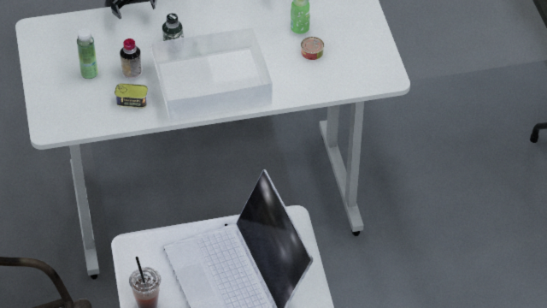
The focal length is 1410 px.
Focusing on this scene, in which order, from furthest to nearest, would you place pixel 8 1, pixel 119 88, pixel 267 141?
pixel 8 1
pixel 267 141
pixel 119 88

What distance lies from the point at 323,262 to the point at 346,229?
0.171 metres

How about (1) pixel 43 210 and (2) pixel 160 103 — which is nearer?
(2) pixel 160 103

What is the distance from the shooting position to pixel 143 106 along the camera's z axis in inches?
172.50

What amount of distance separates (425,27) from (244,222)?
191.4 cm

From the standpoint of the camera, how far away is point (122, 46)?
457.0 centimetres

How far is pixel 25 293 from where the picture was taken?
192.06 inches

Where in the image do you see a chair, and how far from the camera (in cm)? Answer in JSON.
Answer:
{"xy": [50, 272], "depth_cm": 426.6}

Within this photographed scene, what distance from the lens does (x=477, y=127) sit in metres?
5.412

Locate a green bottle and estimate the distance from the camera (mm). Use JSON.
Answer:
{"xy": [87, 73], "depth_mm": 4445}

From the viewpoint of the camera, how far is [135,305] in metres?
4.018

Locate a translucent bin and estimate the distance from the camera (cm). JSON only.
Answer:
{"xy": [202, 78], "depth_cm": 447.3}

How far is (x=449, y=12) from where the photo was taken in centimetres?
584.9

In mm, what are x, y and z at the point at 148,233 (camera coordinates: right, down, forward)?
(-372, 237, 4191)

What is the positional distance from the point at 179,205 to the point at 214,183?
162 mm

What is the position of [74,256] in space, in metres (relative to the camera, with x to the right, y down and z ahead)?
(-0.702, 0.361, 4.989)

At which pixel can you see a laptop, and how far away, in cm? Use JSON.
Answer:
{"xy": [249, 247], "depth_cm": 413.7}

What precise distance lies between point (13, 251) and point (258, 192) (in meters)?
1.283

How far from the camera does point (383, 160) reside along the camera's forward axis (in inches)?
208.61

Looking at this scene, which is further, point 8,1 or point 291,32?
point 8,1

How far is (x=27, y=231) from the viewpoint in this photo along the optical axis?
5063 mm
